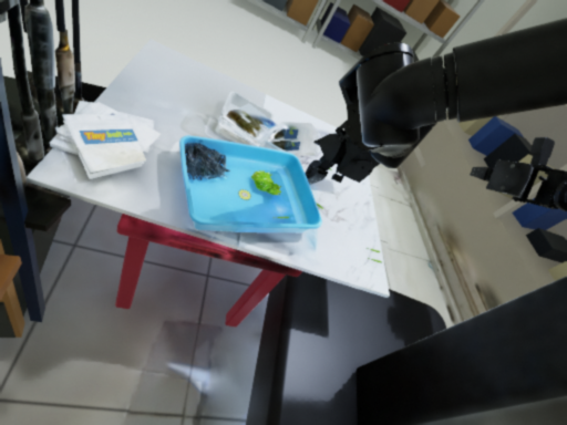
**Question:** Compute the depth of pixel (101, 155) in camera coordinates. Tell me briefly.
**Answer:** About 60.9 centimetres from the camera.

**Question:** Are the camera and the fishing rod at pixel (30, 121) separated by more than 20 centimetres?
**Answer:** yes

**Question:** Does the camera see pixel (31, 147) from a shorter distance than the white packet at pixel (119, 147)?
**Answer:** yes

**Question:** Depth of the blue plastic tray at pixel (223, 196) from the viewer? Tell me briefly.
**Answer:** 71.6 centimetres.

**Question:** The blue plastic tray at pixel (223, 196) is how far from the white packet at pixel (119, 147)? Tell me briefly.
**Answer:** They're about 22.5 centimetres apart.

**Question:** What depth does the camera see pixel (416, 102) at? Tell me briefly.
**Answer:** It's 37.2 centimetres away.

